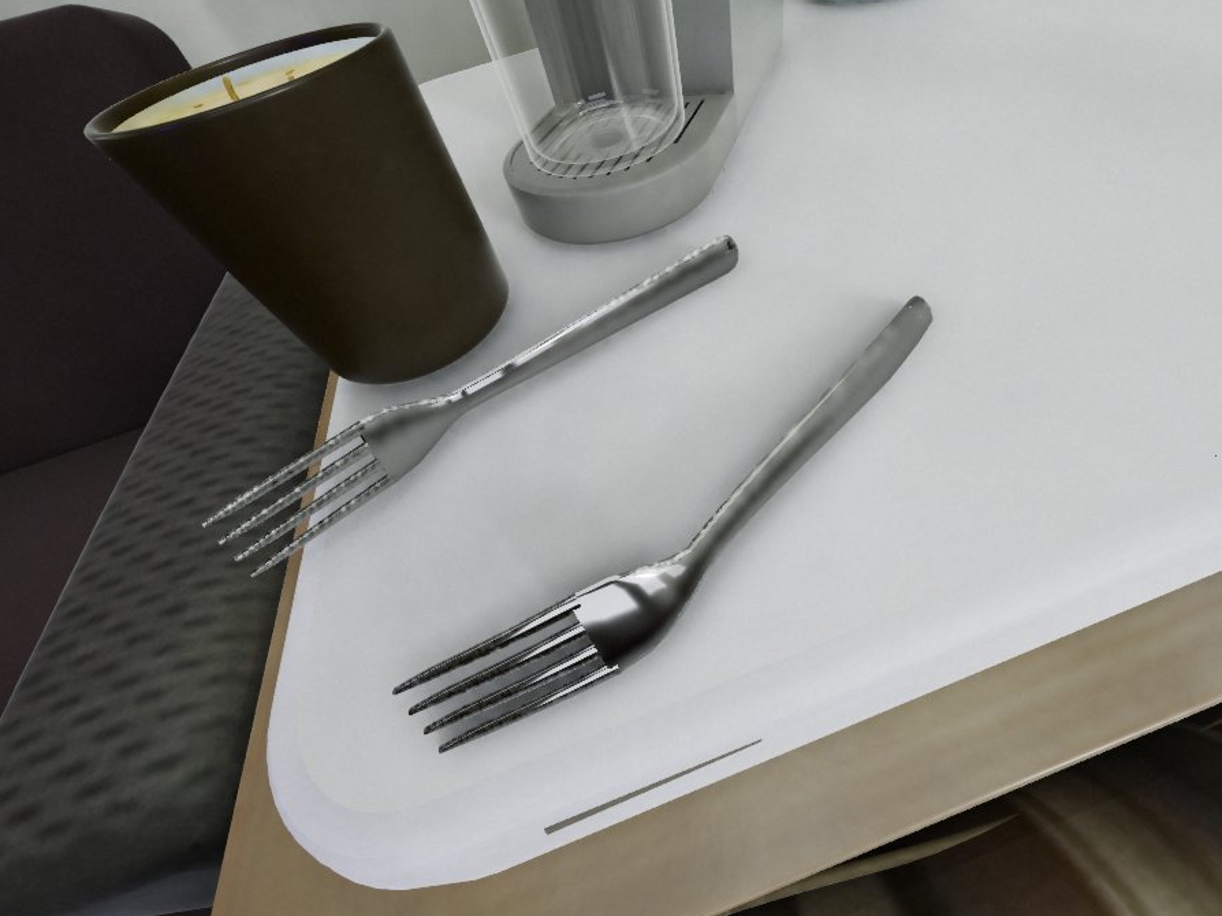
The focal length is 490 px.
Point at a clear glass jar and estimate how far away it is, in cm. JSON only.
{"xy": [580, 78], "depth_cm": 19.1}
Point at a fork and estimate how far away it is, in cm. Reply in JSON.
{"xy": [667, 591], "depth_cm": 11.4}
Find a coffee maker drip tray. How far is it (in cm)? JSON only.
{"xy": [596, 226], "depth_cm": 22.8}
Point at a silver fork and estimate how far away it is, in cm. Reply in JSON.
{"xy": [421, 428], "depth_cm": 16.5}
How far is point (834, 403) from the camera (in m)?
0.144
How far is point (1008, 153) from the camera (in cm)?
22.7
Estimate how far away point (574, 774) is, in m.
0.107
